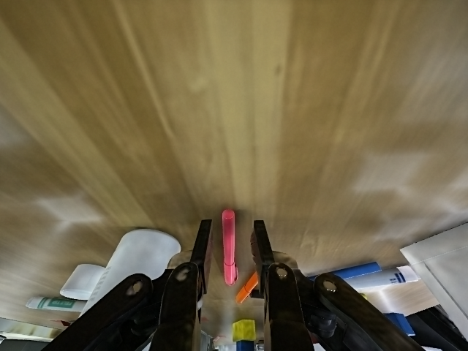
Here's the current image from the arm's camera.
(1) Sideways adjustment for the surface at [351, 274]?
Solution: Right 12.9 cm
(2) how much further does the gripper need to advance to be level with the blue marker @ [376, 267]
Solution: 2.9 cm
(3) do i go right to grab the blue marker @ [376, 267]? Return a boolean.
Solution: True
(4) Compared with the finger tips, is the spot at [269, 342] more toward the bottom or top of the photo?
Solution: Bottom
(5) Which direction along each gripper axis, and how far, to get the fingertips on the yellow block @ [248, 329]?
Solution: Right 3.6 cm, down 38.0 cm and forward 12.9 cm
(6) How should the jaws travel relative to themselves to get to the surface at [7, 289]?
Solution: Left 32.5 cm, down 16.0 cm and forward 6.8 cm
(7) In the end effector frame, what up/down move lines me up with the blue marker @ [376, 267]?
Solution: Down 7.0 cm
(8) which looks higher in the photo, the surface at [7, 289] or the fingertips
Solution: The fingertips
